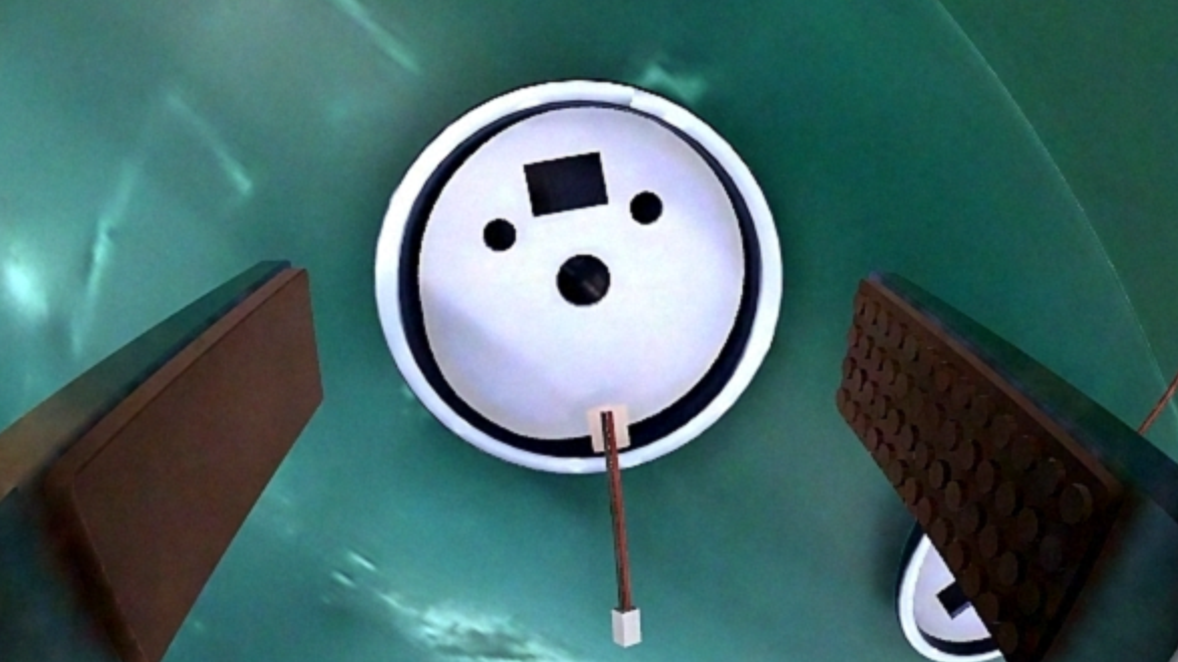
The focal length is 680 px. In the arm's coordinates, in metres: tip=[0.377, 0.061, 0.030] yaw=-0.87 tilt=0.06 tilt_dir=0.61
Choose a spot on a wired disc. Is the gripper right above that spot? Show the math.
Wired disc: pixel (496, 366)
Going straight down, the gripper lands at: (577, 283)
Offset right in the picture ~ -0.013 m
Offset up in the picture ~ -0.012 m
Picture right, in the arm's axes = (cos(yaw), sin(yaw)) = (cos(-0.87), sin(-0.87)) = (0.645, -0.764)
Picture up, in the arm's axes = (-sin(yaw), cos(yaw)) = (0.764, 0.645)
Move = offset right * picture right + offset up * picture up = -0.013 * (0.645, -0.764) + (-0.012) * (0.764, 0.645) = (-0.018, 0.002) m
Goal = tip + move = (0.377, 0.061) + (-0.018, 0.002) = (0.359, 0.063) m
Length of the move = sqrt((-0.018)**2 + 0.002**2) = 0.018 m
Lined up (within 0.02 m)? 0.018 < 0.02, so yes
